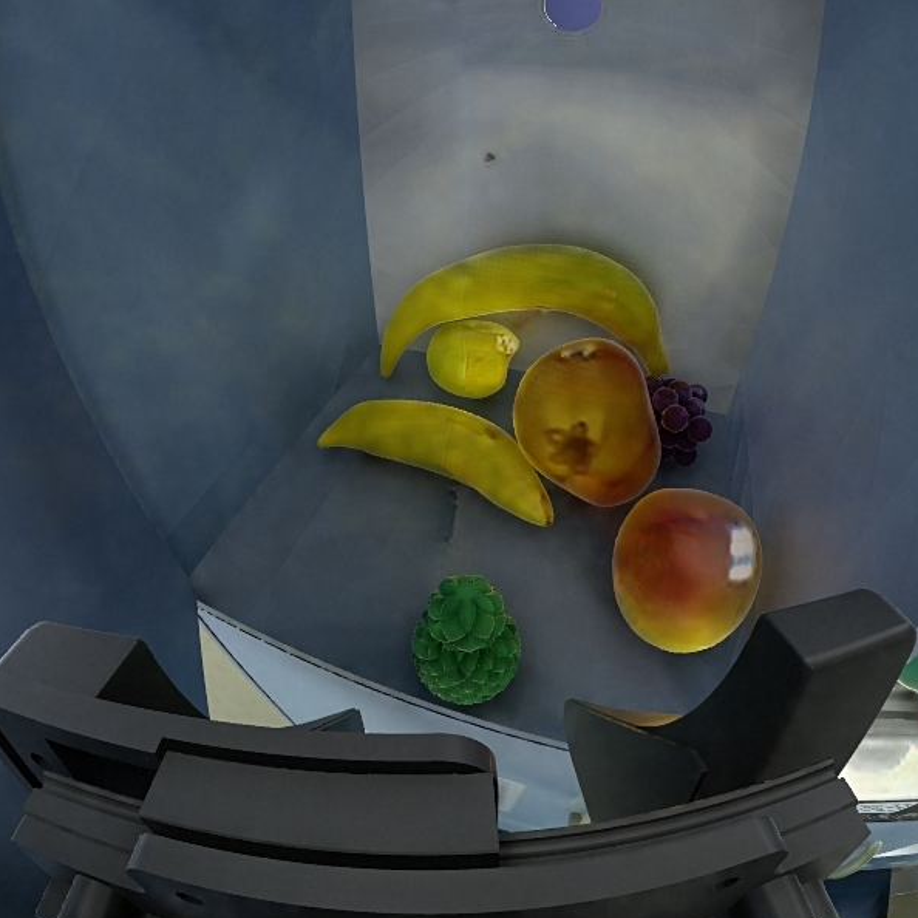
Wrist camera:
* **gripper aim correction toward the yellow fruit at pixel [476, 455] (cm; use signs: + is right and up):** (+1, +4)
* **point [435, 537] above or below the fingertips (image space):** above
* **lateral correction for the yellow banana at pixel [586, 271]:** right
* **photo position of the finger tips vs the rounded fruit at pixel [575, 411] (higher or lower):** lower
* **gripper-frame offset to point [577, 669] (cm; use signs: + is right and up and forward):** (+5, -3, +5)
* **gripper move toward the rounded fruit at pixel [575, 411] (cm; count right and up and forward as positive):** (+5, +7, +11)
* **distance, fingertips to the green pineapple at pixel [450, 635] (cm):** 3
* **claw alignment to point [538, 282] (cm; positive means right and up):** (+5, +12)
